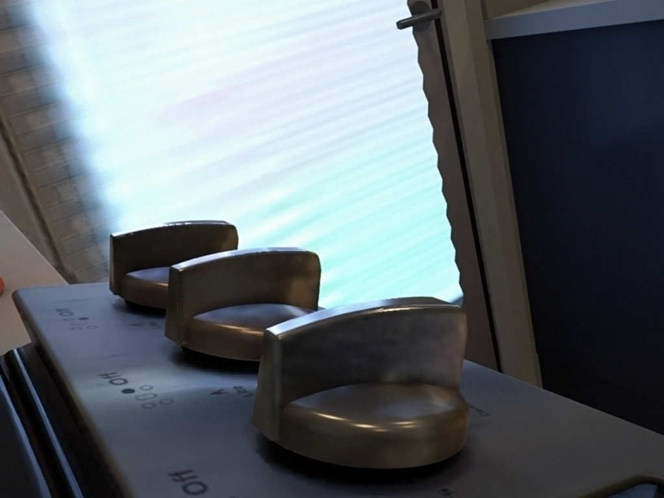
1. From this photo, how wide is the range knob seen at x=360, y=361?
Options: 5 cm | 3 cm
5 cm
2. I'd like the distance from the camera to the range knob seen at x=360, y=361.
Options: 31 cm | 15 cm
15 cm
